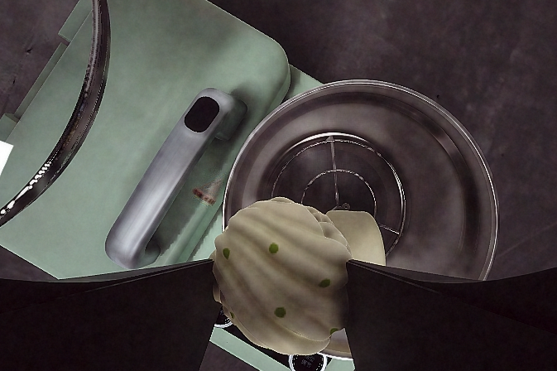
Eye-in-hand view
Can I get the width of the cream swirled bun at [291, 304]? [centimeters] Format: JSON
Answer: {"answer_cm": 4.6}
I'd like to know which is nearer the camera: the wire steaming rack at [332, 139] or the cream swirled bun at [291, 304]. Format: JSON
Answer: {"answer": "cream swirled bun"}
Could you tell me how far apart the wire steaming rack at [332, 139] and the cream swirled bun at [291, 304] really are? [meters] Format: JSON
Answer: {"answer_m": 0.138}
